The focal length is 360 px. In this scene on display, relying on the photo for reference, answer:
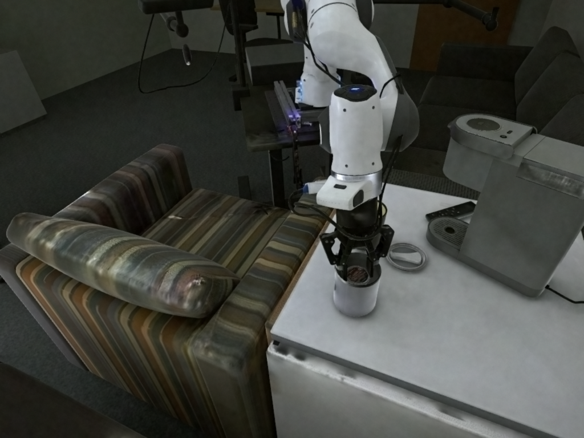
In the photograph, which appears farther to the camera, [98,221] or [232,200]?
[232,200]

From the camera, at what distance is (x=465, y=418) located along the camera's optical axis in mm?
606

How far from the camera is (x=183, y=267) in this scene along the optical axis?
778 millimetres

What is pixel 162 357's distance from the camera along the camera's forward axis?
87.8 centimetres

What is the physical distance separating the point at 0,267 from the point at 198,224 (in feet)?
1.945

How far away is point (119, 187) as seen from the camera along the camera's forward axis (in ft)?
4.131

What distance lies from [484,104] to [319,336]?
202.9 cm

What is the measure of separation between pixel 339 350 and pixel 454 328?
0.233m

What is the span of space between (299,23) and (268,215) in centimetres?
71.8

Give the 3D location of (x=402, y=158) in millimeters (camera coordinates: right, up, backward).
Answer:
(522, 286, -1698)

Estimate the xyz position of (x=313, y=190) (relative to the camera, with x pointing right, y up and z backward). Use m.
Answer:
(0.042, 0.056, -0.697)

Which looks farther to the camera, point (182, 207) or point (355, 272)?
point (182, 207)

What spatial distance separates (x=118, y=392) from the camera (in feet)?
4.350

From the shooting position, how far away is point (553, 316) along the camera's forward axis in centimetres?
71.9

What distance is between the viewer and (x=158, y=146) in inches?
58.66

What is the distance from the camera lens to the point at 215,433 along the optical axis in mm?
1075

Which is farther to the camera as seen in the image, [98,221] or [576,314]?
[98,221]

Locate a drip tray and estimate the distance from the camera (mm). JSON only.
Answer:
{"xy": [453, 236], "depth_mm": 864}

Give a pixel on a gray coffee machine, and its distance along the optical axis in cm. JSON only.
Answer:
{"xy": [539, 231], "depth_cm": 67.2}
